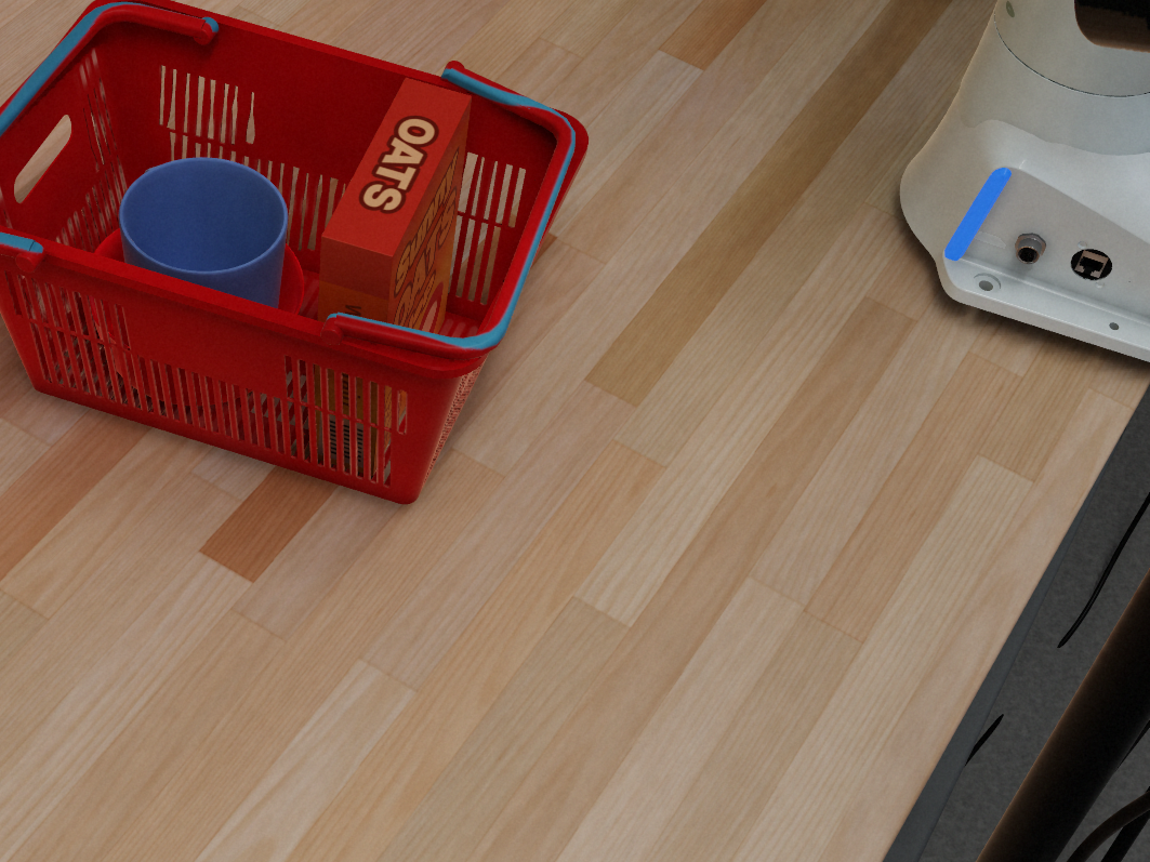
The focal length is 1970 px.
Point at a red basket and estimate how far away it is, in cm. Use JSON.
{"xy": [95, 63], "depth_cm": 108.4}
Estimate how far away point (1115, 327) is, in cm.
117.1
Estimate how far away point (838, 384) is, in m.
1.156
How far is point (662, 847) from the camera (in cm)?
95.7
